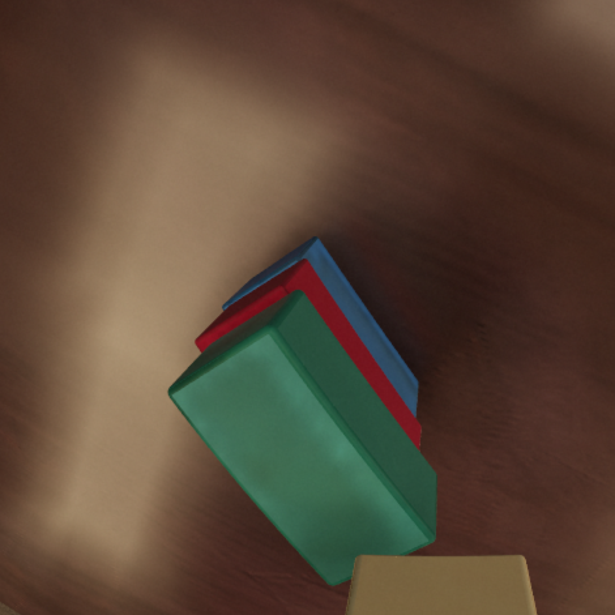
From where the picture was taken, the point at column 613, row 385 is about 0.197 m away.
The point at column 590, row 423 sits 0.203 m from the camera.
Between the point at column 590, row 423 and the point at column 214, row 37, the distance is 0.179 m.
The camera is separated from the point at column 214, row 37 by 0.191 m.
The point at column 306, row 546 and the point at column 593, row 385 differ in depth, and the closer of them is the point at column 306, row 546.
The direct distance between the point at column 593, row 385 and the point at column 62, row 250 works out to 0.193 m.
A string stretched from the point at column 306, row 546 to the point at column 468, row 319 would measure 0.096 m.
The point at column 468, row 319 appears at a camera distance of 0.201 m.
